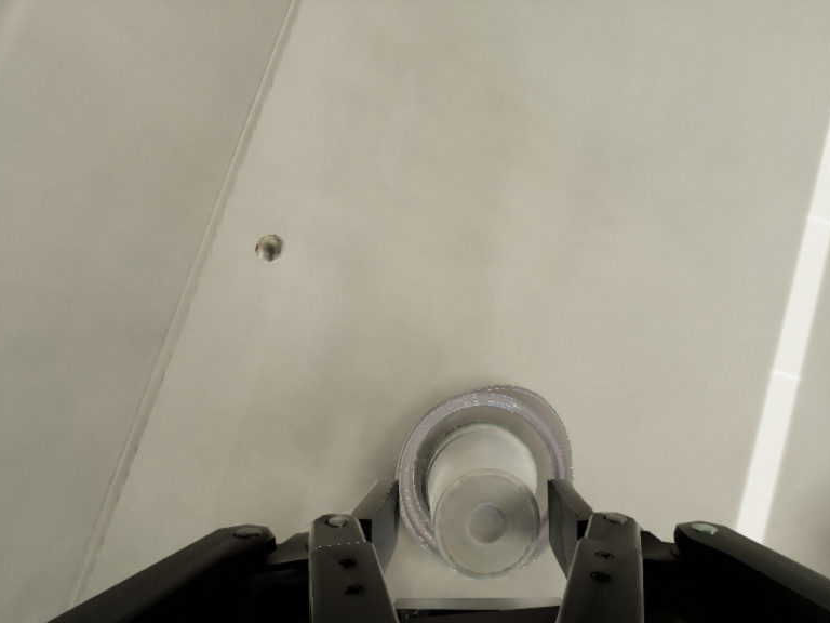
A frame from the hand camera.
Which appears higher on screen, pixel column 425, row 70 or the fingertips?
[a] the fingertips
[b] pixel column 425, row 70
[b] pixel column 425, row 70
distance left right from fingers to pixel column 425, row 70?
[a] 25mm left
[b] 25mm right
[a] 25mm left
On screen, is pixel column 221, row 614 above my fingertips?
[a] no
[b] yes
[a] no
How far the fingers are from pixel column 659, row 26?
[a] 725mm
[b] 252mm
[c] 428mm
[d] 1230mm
[b] 252mm
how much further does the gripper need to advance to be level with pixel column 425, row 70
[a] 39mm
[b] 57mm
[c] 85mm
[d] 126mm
[b] 57mm
